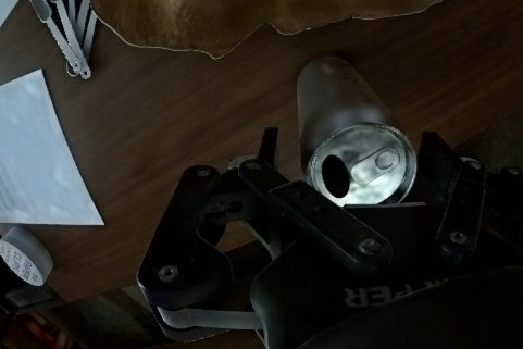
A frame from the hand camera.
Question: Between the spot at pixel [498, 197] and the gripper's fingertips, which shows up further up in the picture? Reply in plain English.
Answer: In the picture, the gripper's fingertips appear further up.

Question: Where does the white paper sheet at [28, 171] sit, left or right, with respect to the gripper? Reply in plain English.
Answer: Left, no doubt.

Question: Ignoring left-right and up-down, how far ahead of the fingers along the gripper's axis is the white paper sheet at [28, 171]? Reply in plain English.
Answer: 11.6 cm or so.

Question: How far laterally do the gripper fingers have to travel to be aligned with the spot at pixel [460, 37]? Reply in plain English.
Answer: My estimate is 12.9 cm to the right.

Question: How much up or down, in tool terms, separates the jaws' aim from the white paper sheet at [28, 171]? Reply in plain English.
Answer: Should be 10.4 cm down.

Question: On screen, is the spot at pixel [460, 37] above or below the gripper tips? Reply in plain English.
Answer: In the photo, the spot at pixel [460, 37] is above the gripper tips.

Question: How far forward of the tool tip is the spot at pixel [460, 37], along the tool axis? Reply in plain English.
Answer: About 11.8 cm.

